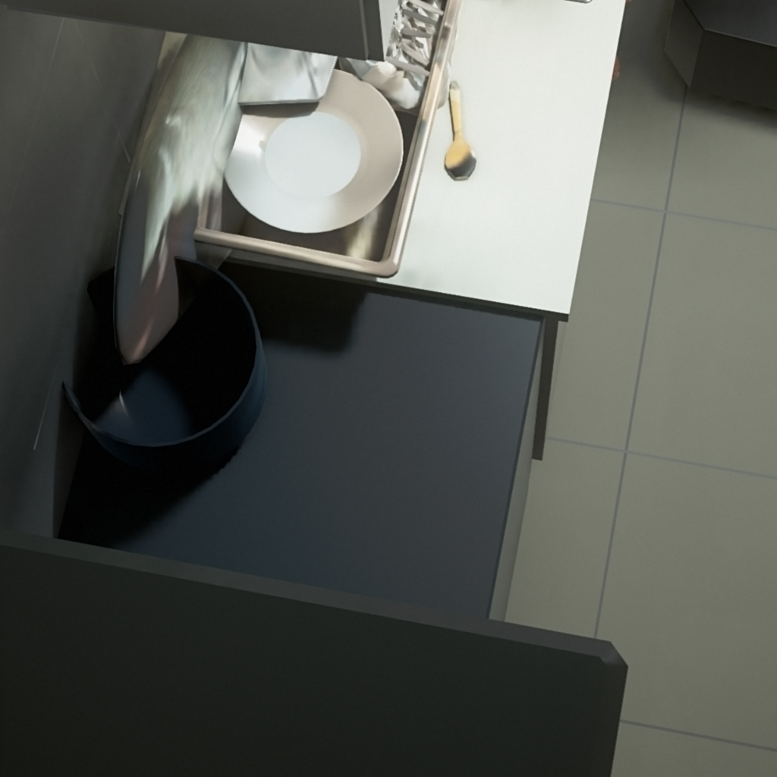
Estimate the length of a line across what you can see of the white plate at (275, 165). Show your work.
Real span ≈ 22.4 cm
Edge pixels: (231, 190), (399, 124)
Span in the image = sqrt((399 - 231)^2 + (190 - 124)^2) = 180 px
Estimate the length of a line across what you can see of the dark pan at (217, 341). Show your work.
Real span ≈ 25.9 cm
Edge pixels: (143, 469), (198, 260)
Span in the image = sqrt((198 - 143)^2 + (469 - 260)^2) = 216 px
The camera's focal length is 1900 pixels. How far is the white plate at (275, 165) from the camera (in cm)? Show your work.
Distance = focal length * real span / span in the image = 1900 * 22.4 / 180 = 236.4 cm
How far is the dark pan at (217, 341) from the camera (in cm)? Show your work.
Distance = focal length * real span / span in the image = 1900 * 25.9 / 216 = 227.8 cm
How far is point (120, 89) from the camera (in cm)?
226.5
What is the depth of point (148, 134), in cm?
222.6
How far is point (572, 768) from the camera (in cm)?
129.5
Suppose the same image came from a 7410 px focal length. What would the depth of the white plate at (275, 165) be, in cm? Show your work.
Distance = focal length * real span / span in the image = 7410 * 22.4 / 180 = 922.1 cm
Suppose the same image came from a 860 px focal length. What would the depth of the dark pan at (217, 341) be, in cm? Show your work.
Distance = focal length * real span / span in the image = 860 * 25.9 / 216 = 103.1 cm
